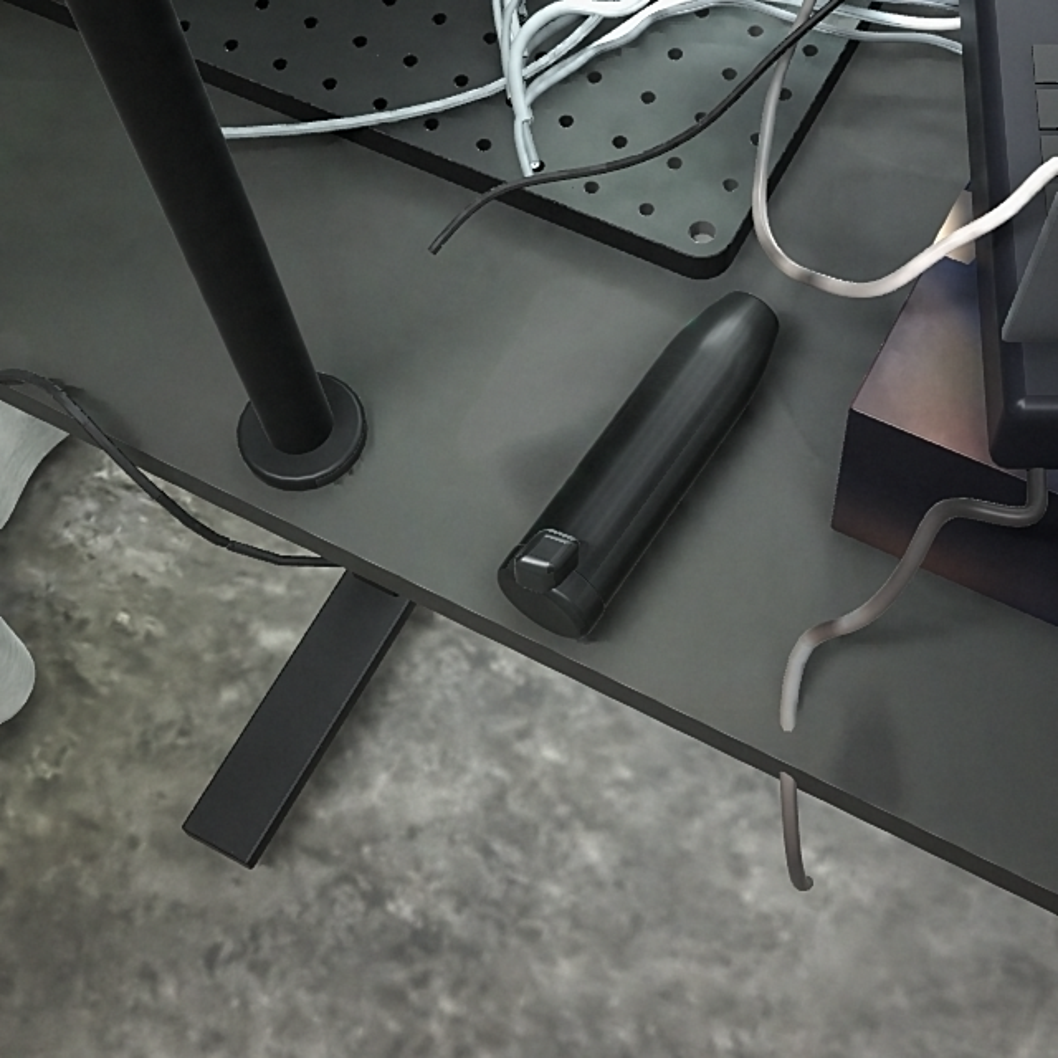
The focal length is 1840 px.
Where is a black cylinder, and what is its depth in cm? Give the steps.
Location: (574, 594)
Edges: (530, 619), (759, 299)
Span in pixels = sqrt((759 - 530)**2 + (619 - 299)**2) = 393 px
Physical span ~ 15.2 cm
Distance = focal length * physical span / span in pixels = 1840 * 15.2 / 393 = 71.2 cm
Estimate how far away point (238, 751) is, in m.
1.612
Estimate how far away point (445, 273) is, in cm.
76.1
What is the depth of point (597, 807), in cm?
165.9
